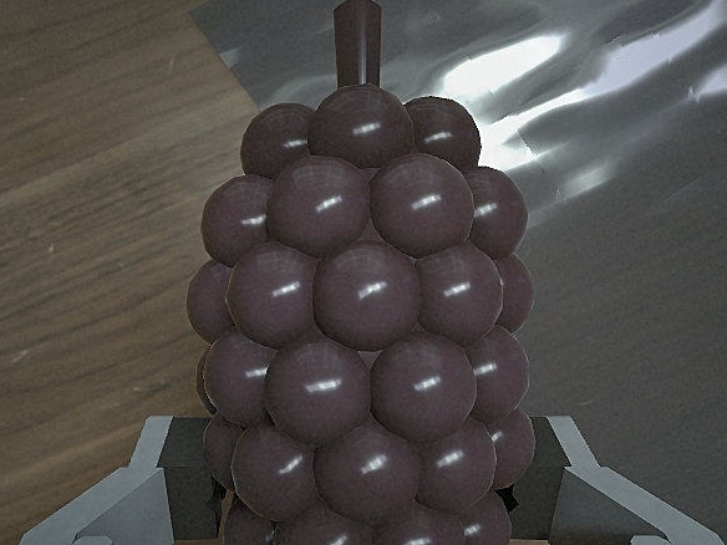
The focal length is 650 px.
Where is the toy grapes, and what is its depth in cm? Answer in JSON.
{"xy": [346, 263], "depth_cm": 9.3}
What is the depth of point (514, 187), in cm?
10.7
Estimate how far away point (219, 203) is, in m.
0.106
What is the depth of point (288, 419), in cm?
9.5
